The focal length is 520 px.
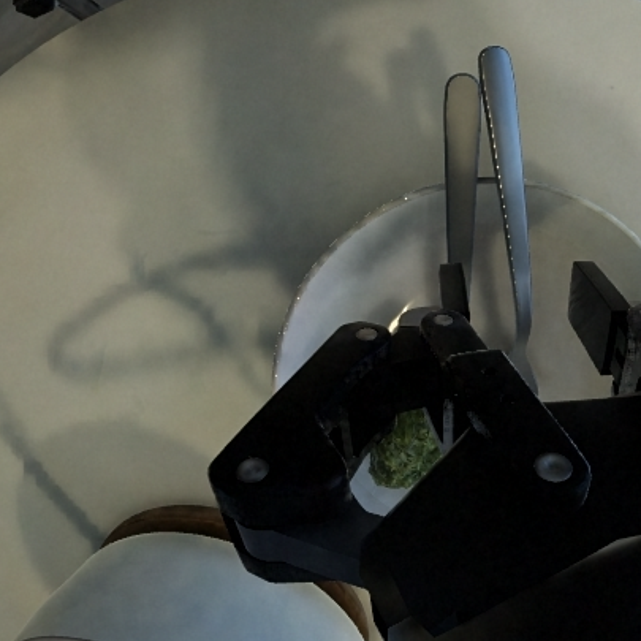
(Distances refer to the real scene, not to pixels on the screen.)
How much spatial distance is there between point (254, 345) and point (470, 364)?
179 mm

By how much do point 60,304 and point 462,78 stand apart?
24.2 centimetres

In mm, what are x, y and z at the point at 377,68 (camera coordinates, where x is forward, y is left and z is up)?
(230, -24, 121)

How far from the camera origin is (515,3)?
0.213 meters

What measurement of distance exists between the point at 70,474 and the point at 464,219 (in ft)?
0.912

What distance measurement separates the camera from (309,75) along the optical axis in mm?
235

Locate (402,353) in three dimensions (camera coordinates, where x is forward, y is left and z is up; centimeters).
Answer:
(12.1, -1.9, -0.8)

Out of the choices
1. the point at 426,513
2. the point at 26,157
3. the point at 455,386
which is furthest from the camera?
the point at 26,157

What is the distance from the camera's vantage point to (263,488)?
0.080 meters

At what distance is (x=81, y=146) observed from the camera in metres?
0.258

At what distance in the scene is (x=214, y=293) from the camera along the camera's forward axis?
0.262 m

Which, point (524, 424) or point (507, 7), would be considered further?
point (507, 7)

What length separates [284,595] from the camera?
0.230 m

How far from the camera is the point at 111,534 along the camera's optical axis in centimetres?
29.1

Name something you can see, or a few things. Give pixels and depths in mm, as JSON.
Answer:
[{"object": "silver utensil", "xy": [459, 195], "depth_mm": 182}]

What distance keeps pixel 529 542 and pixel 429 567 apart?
0.048ft

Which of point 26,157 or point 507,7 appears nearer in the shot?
point 507,7

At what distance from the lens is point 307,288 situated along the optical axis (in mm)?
199
